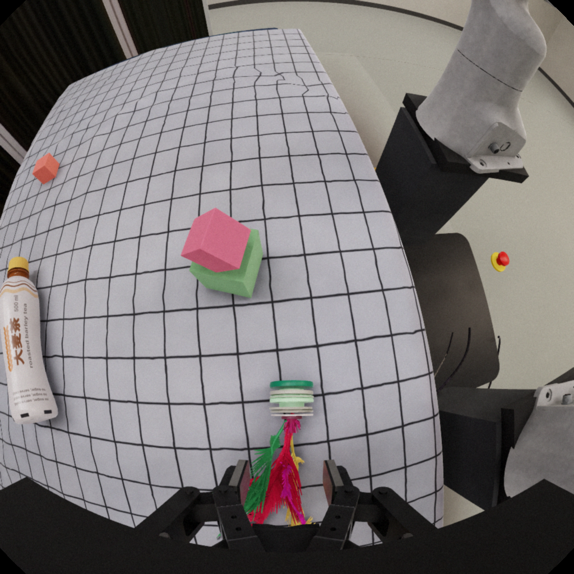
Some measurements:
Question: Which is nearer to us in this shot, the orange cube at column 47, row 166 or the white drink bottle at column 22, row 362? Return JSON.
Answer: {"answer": "white drink bottle"}

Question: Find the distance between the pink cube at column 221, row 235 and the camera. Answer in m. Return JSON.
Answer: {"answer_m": 0.184}

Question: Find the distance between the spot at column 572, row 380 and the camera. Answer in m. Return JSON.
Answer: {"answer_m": 0.205}

